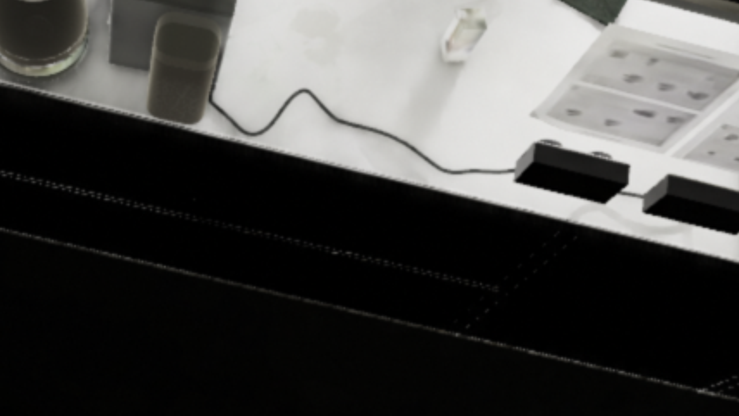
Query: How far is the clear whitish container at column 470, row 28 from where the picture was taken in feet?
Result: 6.5 feet
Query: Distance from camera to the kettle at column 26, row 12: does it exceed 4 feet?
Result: yes
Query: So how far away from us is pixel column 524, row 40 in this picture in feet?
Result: 7.0 feet
